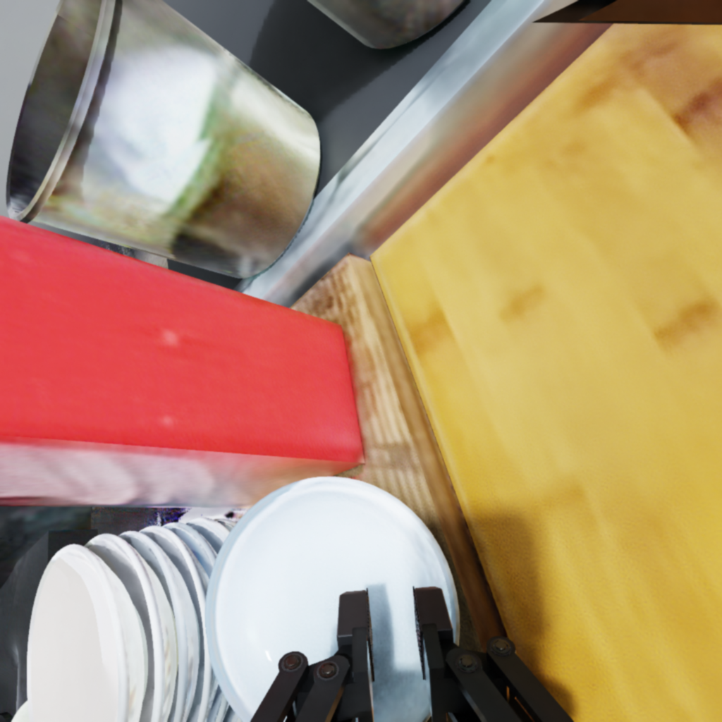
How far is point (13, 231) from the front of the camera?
15.9cm

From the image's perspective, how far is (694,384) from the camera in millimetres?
166

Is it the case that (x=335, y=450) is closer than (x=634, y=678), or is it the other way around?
(x=634, y=678)

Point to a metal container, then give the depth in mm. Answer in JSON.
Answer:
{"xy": [175, 172], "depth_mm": 231}

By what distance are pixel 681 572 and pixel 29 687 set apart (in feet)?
0.886

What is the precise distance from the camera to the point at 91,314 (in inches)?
6.58

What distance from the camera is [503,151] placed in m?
0.234

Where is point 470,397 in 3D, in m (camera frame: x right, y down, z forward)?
(0.046, 0.015, 0.222)

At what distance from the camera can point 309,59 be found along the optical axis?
0.316 meters

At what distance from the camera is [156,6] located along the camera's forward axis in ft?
0.731

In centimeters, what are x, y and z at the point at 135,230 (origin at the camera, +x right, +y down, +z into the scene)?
(-10.6, -6.1, 24.9)

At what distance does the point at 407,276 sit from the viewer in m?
0.260

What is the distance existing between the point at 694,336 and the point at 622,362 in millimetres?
23

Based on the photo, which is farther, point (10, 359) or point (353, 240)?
point (353, 240)

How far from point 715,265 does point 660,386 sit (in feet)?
0.136

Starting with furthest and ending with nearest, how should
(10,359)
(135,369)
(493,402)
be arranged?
(493,402) → (135,369) → (10,359)

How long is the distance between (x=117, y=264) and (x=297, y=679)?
0.461ft

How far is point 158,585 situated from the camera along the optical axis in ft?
0.685
